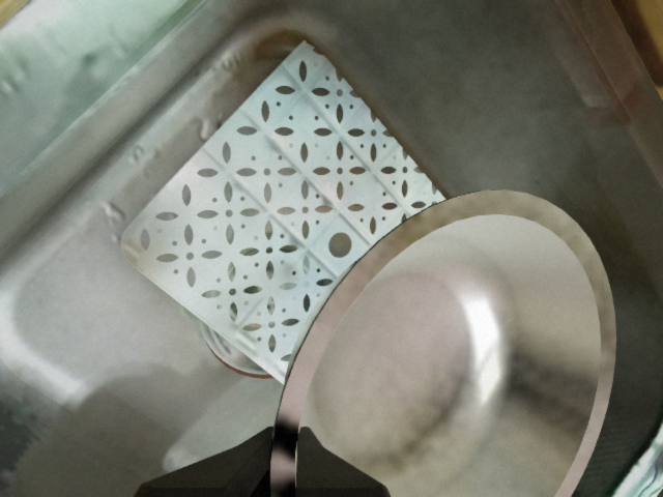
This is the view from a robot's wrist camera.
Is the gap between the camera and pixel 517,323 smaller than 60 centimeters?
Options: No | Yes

Yes

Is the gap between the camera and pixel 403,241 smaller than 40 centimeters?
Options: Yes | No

Yes

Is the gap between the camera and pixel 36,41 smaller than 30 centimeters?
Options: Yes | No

Yes

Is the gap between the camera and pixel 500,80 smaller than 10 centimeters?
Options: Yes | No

No

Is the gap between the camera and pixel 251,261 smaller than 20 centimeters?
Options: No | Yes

No

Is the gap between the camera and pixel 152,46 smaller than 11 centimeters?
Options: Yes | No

No

